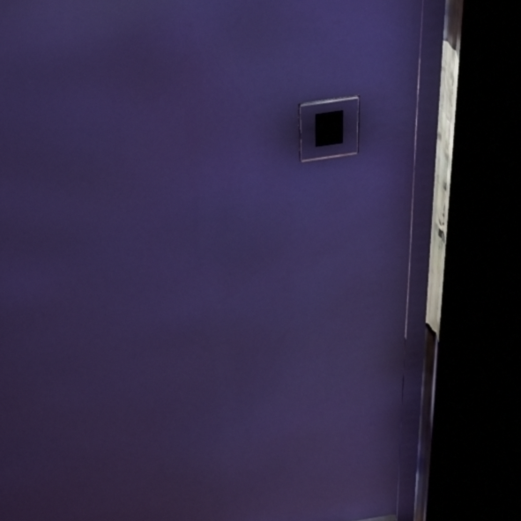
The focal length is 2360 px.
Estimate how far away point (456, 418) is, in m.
3.64
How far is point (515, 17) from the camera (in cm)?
286.1
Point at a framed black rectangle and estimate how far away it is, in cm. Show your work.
Position in the image: (331, 135)
Edges: (315, 128), (342, 128)
Apparent size = 342 - 315 = 27 px
Actual size: about 3.7 cm
Distance from the camera = focal length * actual size / apparent size = 2360 * 3.7 / 27 = 323.4 cm
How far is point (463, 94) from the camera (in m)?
2.97
